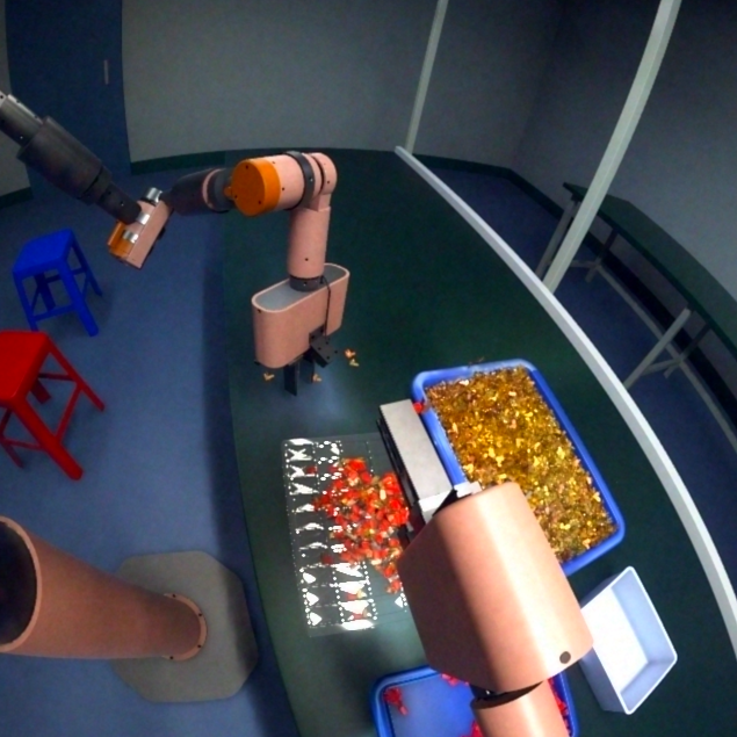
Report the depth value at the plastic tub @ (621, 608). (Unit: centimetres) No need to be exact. 40
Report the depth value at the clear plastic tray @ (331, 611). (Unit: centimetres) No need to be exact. 38
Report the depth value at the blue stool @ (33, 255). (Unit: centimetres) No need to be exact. 114
